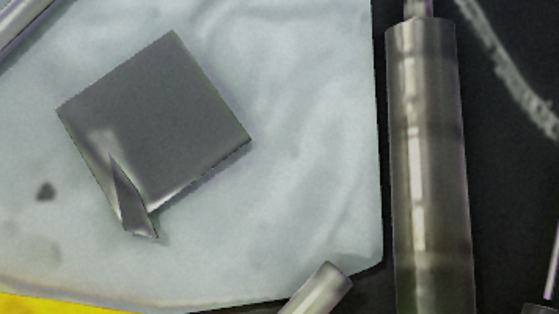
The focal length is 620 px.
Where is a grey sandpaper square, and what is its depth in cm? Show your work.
Position in the image: (137, 110)
Edge pixels: (95, 180), (219, 95)
Size in pixels = √((219 - 95)² + (180 - 95)²) = 150 px
True size ≈ 4.2 cm
Depth = focal length · true size / size in pixels = 620 · 4.2 / 150 = 17.4 cm
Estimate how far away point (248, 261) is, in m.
0.18
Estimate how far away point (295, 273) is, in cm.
17.7
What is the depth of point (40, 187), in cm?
17.7
